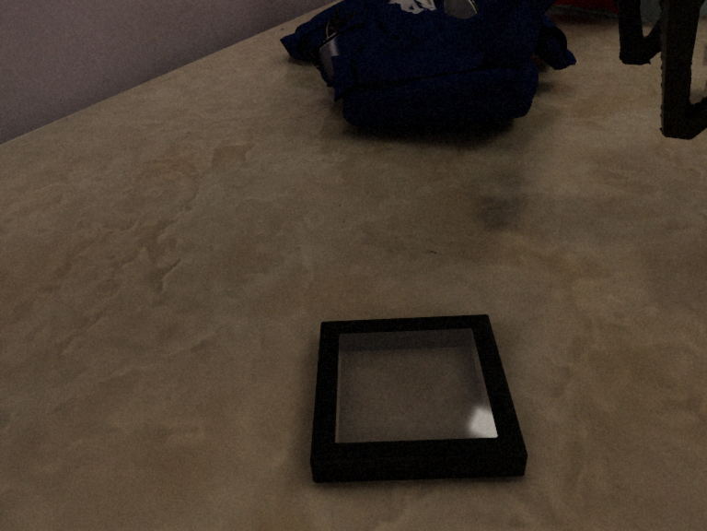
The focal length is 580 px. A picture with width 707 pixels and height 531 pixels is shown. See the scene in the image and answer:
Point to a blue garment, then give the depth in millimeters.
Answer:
(483, 81), 366 millimeters

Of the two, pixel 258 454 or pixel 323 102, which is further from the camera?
pixel 323 102

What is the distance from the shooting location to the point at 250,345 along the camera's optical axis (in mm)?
250

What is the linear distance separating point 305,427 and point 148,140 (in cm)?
31.5

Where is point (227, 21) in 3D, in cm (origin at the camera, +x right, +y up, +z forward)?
(-15.6, 30.2, 71.6)

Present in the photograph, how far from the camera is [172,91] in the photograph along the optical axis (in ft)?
1.78

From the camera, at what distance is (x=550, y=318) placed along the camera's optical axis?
252mm

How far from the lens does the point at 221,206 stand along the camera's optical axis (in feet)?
1.16

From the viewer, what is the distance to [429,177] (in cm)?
36.8

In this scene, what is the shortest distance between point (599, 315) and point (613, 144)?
0.19 metres

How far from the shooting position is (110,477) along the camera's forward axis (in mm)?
200

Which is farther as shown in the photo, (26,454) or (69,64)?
(69,64)

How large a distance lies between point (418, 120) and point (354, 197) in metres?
0.10

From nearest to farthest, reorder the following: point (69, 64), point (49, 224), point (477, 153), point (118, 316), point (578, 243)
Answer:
1. point (118, 316)
2. point (578, 243)
3. point (49, 224)
4. point (477, 153)
5. point (69, 64)

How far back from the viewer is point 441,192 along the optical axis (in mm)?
351

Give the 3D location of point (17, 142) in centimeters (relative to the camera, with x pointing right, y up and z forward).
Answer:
(-26.9, 9.8, 46.2)

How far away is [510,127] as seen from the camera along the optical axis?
0.42 meters

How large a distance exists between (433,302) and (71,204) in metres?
0.25
